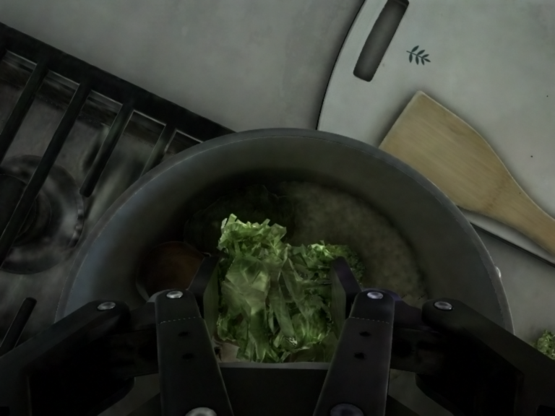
<question>What's the camera's distance to the green vegetable at pixel (259, 246) (cm)?</question>
<answer>16.8</answer>
<question>How far away does the spot at (423, 321) sit from the point where this was shot (cm)?</question>
<answer>11.7</answer>
<question>what's the real distance the spot at (539, 200) to the hob grate at pixel (53, 63)
Answer in cm.</question>
<answer>39.1</answer>
<question>Estimate how far from the lens the spot at (549, 160) is. Answer in cm.</question>
<answer>33.1</answer>
